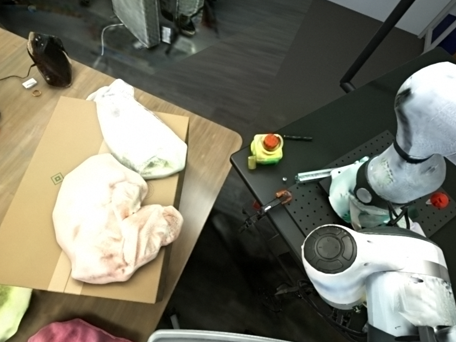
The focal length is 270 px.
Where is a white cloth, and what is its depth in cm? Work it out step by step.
Pixel: (139, 140)
Edge pixels: (114, 157), (157, 116)
Size in pixels = √((157 − 114)² + (157 − 116)²) = 59 px
Physical size ≈ 15.3 cm
Depth = focal length × physical size ÷ size in pixels = 270 × 15.3 ÷ 59 = 70.0 cm
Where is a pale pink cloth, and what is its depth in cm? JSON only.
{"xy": [91, 216], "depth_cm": 53.6}
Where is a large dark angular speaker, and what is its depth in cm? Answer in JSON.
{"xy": [47, 58], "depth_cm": 94.1}
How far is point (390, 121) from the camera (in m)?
0.898
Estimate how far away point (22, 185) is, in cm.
60.1
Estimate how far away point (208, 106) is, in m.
1.982
